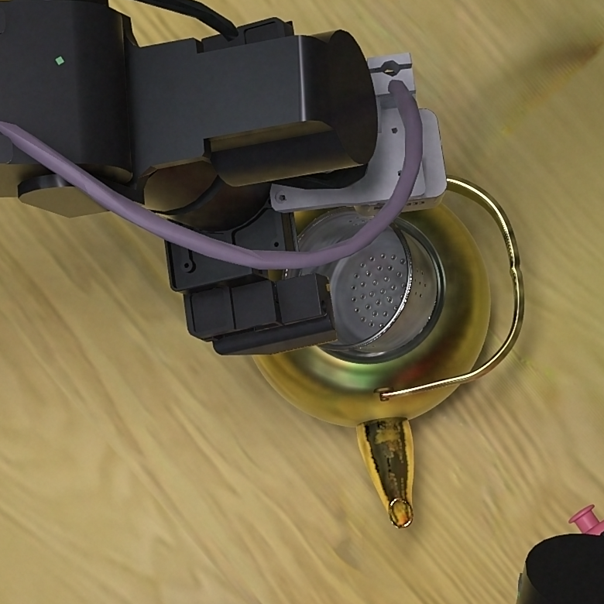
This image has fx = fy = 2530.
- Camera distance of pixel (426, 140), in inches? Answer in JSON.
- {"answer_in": 44.8}
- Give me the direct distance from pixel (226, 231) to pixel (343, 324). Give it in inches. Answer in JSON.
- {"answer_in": 7.3}
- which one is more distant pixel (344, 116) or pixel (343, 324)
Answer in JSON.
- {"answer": "pixel (343, 324)"}
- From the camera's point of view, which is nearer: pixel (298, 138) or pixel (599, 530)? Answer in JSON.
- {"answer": "pixel (298, 138)"}
